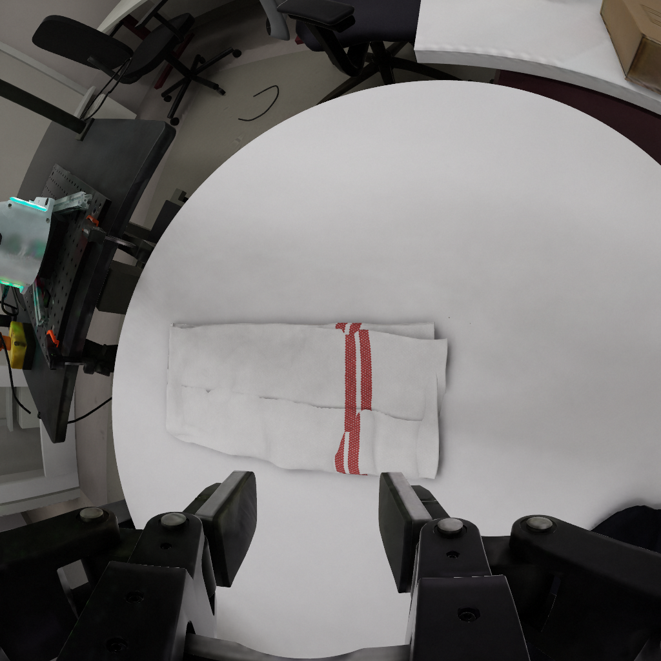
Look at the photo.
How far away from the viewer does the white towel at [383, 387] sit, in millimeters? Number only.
276
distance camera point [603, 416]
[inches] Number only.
8.2
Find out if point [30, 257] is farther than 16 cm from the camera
Yes
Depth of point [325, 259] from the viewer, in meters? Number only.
0.315
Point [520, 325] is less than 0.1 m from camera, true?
No
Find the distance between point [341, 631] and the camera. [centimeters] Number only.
27.2
